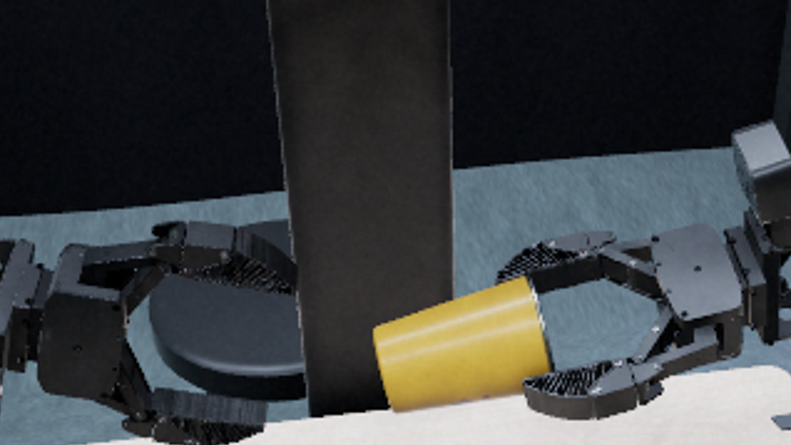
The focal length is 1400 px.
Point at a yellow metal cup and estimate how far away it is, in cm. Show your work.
Pixel: (491, 364)
Opposite edges: (383, 380), (544, 326)
Size in the image = √((544 − 383)² + (380 − 326)²) = 170 px
Physical size ≈ 11.1 cm
Depth = focal length × physical size ÷ size in the image = 1400 × 11.1 ÷ 170 = 91.4 cm
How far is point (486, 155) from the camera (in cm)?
289.5
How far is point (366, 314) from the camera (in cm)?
132.1
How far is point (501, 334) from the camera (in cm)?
91.0
